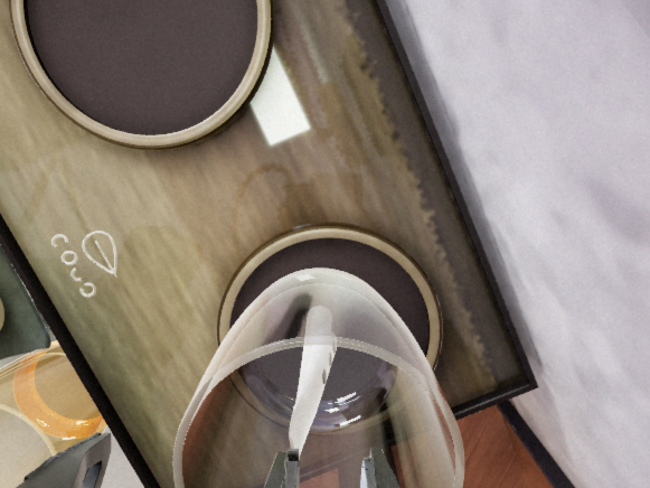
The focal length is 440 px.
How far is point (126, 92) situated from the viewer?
16.2 centimetres

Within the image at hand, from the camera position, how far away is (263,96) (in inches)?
6.58

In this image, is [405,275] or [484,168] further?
[405,275]

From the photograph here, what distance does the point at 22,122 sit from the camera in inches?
6.63

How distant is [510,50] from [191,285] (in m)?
0.141

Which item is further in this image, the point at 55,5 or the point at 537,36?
the point at 55,5

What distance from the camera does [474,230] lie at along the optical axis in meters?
0.173

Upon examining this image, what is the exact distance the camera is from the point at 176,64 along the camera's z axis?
16.0 centimetres

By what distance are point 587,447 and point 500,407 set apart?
0.444 ft

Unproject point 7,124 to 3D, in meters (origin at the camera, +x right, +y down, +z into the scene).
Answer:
(-0.123, -0.046, 0.168)

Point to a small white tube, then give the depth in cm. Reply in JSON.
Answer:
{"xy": [312, 378], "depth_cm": 12.9}

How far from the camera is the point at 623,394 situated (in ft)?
0.408

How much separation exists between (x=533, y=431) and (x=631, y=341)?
0.648 feet

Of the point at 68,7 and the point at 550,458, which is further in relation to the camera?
the point at 550,458

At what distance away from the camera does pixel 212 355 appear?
188 mm

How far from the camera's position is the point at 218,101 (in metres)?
0.163

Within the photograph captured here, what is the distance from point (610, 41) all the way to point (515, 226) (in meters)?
0.085

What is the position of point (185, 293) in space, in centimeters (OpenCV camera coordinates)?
(-5.9, 2.1, 18.3)
